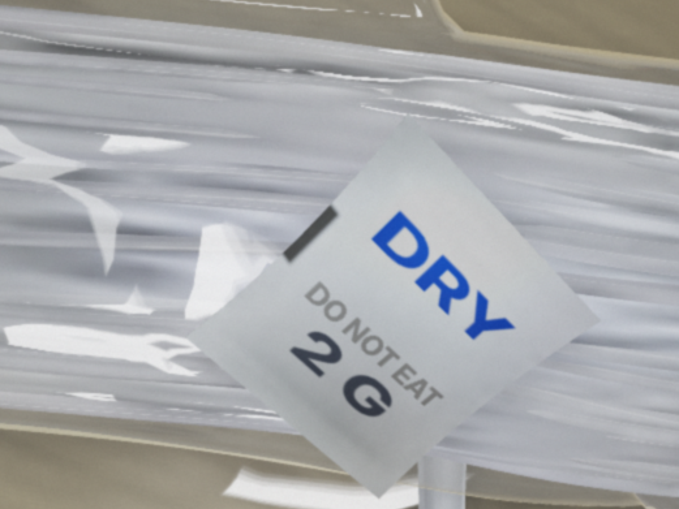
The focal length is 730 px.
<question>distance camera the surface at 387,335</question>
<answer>4.0 in</answer>
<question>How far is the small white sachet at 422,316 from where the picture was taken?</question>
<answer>4.0 in</answer>
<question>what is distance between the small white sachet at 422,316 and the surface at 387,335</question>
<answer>0.2 in</answer>
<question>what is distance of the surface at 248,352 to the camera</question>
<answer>4.2 in</answer>
